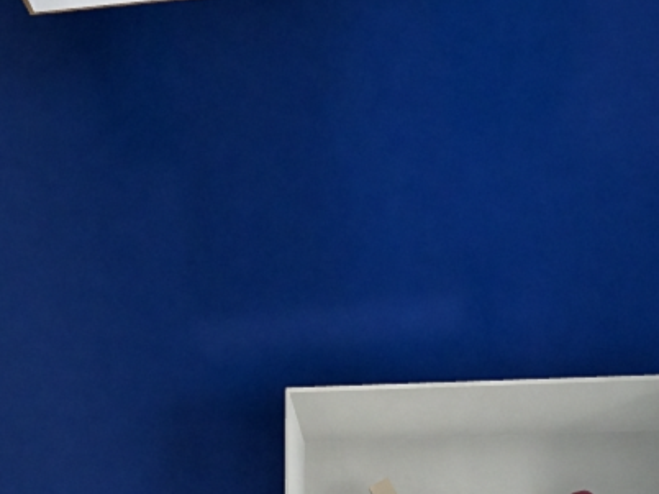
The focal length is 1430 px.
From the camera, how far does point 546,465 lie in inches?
5.23

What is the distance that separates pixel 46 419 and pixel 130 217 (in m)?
0.022

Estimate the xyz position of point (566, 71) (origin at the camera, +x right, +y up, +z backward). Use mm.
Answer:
(25, 19, -150)

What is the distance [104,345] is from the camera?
0.142 m

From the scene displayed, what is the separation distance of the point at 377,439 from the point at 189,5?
0.175 ft

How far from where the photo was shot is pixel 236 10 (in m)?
0.156

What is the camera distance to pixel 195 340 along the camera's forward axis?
0.463 feet

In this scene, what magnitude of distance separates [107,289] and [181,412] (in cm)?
1.5

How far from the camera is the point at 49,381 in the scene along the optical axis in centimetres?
14.1

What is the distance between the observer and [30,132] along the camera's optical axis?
0.152 m

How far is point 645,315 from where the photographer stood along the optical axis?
5.44 inches

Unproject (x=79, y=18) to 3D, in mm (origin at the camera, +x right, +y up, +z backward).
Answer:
(-27, 25, -157)

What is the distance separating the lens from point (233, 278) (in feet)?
0.471

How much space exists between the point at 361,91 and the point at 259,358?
1.22 inches

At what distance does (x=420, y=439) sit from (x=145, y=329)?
1.16 inches

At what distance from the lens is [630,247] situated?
14.1 cm

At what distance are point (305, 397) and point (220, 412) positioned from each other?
0.015 metres

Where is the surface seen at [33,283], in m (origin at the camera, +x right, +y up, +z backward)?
(-0.030, -0.004, -0.145)
